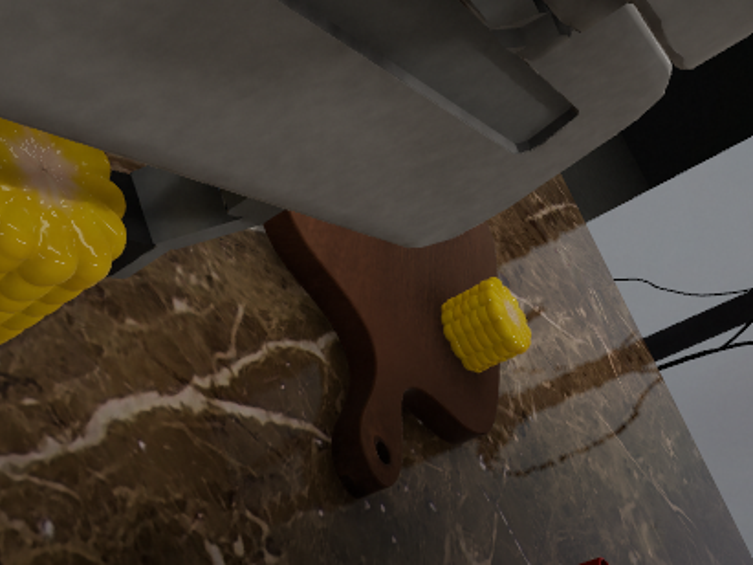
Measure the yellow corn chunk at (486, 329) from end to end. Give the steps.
Physical size ≈ 4.4 cm
Opposite edges: (467, 289), (502, 361)
Size in pixels = sqrt((502 - 467)^2 + (361 - 289)^2) = 80 px
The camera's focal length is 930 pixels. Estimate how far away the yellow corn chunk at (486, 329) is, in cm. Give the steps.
Depth = focal length * physical size / size in pixels = 930 * 4.4 / 80 = 51.2 cm
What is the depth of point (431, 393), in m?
0.472
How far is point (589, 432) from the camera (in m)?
0.702
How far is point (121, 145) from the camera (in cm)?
14.0
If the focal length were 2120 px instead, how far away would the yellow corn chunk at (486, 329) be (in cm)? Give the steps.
Depth = focal length * physical size / size in pixels = 2120 * 4.4 / 80 = 116.6 cm
